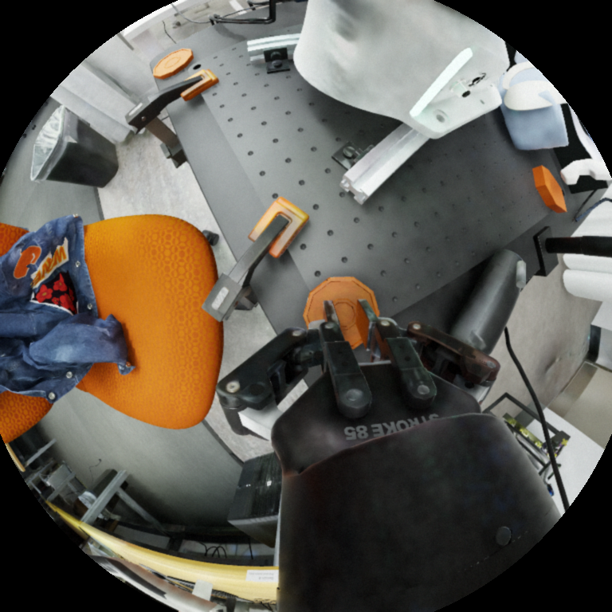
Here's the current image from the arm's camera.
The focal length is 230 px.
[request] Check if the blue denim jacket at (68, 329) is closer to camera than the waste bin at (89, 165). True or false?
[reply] true
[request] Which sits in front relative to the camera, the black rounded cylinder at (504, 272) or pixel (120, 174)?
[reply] the black rounded cylinder at (504, 272)
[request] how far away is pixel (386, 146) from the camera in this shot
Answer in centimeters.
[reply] approximately 14.5 centimeters
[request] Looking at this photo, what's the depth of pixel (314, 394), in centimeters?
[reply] approximately 8.1 centimeters
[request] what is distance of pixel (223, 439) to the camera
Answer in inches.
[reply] approximately 42.5 inches
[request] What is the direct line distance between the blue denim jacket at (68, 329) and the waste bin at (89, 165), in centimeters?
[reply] approximately 103.2 centimeters
